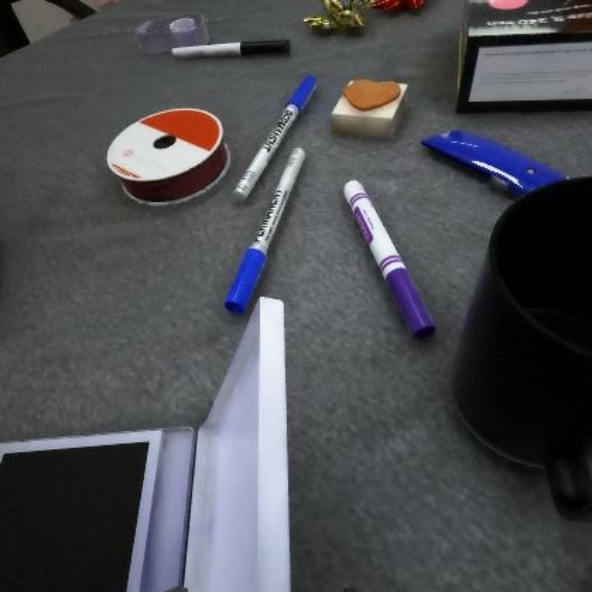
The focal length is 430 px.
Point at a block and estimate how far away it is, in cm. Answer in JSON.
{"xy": [360, 115], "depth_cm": 34.8}
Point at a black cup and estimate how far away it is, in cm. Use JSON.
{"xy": [561, 279], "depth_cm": 19.6}
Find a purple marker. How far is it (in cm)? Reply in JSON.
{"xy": [352, 190], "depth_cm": 30.7}
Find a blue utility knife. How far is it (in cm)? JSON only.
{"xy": [510, 164], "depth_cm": 30.0}
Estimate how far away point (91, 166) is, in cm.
40.0
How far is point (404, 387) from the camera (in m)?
0.235
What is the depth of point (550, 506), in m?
0.193
